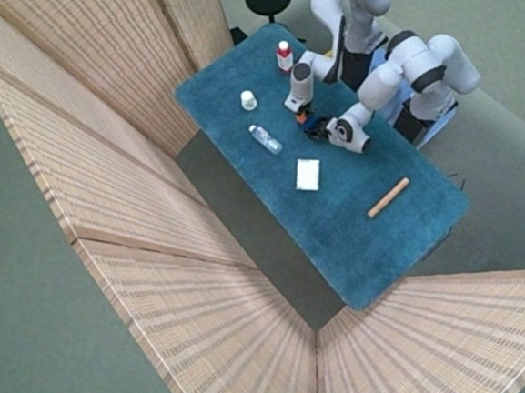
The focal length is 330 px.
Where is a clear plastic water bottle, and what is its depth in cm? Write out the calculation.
Position in the image: (264, 136)
Edge pixels: (253, 128), (279, 150)
Apparent size = √((279 − 253)² + (150 − 128)²) = 34 px
True size ≈ 16.6 cm
Depth = focal length × true size / apparent size = 330 × 16.6 / 34 = 161.1 cm
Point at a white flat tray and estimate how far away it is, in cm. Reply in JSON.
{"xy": [307, 176], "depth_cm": 155.1}
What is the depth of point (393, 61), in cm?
109.1
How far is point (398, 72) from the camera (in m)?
1.078
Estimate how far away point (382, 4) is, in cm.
141.4
